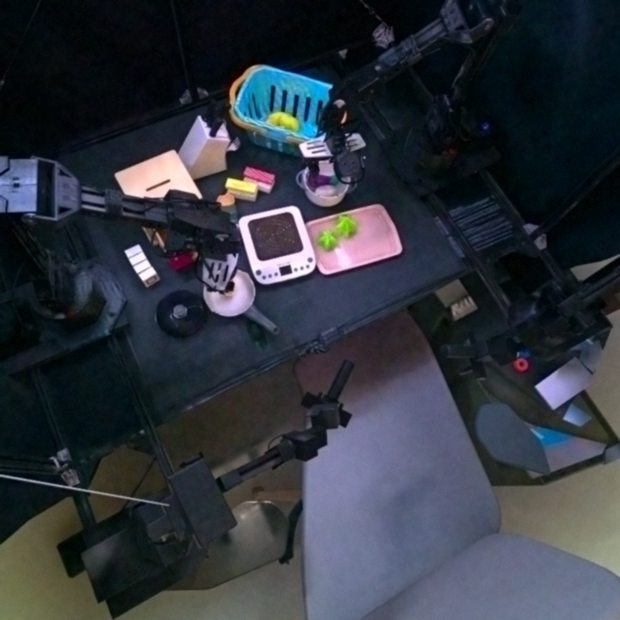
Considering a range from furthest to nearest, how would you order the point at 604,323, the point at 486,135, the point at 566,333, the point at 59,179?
the point at 486,135 → the point at 604,323 → the point at 566,333 → the point at 59,179

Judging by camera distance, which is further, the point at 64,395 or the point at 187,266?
the point at 187,266

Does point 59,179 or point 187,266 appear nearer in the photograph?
point 59,179

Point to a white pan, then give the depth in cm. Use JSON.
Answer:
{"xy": [220, 301], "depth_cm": 113.7}

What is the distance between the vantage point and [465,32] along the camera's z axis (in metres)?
0.869

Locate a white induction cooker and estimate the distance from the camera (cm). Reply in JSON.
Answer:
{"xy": [272, 231], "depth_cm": 117.7}

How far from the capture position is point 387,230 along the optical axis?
123.9cm

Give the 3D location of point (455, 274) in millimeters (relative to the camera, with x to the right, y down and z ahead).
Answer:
(362, -89, 1215)

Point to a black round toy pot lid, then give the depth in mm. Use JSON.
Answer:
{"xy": [173, 320], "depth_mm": 1102}

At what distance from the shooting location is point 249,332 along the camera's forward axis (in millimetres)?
1122

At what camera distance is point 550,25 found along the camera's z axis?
3.551 feet

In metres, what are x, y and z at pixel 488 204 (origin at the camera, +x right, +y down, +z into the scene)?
(0.471, -0.279, 1.293)

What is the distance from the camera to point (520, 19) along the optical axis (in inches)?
43.67

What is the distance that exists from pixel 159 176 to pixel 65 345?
428mm

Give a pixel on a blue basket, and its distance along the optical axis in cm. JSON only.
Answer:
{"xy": [311, 88], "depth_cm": 124.2}

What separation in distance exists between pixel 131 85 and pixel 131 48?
0.104 meters

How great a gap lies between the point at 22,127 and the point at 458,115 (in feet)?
3.320

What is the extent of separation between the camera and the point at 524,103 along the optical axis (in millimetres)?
1168

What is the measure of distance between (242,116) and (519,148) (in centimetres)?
70.4

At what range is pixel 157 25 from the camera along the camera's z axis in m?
1.089

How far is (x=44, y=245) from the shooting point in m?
1.158
